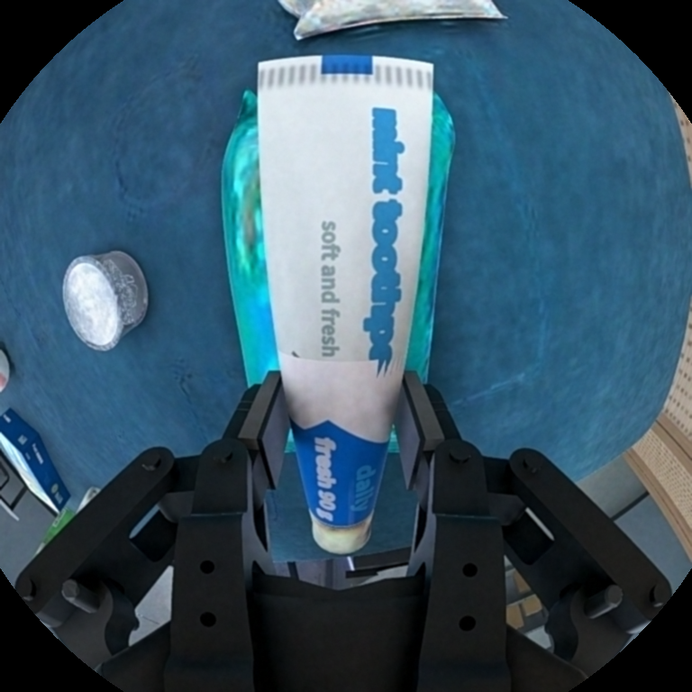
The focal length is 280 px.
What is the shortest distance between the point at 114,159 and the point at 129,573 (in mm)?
210

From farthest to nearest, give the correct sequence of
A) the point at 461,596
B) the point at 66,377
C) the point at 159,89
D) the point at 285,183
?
the point at 66,377
the point at 159,89
the point at 285,183
the point at 461,596

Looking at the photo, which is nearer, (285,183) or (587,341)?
(285,183)

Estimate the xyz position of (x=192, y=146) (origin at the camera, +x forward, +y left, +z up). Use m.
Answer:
(0.113, 0.085, 0.110)

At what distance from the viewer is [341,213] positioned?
2.62 inches

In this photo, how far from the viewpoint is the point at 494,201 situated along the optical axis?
128mm

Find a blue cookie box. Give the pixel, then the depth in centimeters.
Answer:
(53,477), 26.0 centimeters

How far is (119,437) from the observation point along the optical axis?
0.212 m

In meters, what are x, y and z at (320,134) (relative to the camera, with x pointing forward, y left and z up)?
(0.061, 0.007, 0.056)

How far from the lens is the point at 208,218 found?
0.435 feet

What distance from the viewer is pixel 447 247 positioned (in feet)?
0.461

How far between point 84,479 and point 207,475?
464mm

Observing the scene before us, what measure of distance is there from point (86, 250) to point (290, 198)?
0.186 metres

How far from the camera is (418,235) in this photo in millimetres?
72

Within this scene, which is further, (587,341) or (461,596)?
(587,341)

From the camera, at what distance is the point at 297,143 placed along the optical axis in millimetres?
62

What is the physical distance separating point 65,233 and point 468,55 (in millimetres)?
294

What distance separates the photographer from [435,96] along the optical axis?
0.089 m
